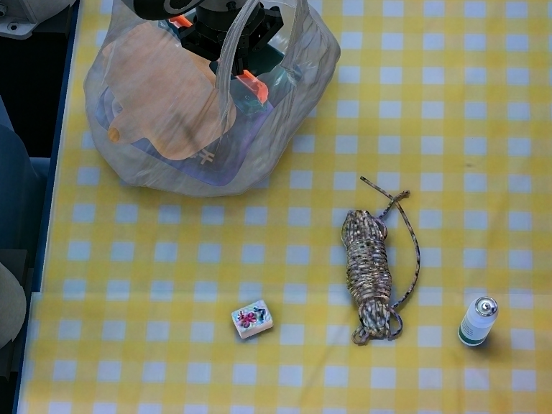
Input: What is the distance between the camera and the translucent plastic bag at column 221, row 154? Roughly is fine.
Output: 1.9 metres or so.
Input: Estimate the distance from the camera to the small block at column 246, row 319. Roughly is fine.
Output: I'd estimate 1.9 metres.
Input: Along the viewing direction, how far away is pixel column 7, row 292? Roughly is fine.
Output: The camera is 1.9 metres from pixel column 7, row 292.
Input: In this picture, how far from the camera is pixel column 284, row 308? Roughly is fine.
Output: It's roughly 1.9 metres from the lens.
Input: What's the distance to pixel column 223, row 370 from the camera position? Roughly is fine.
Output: 1.9 metres or so.
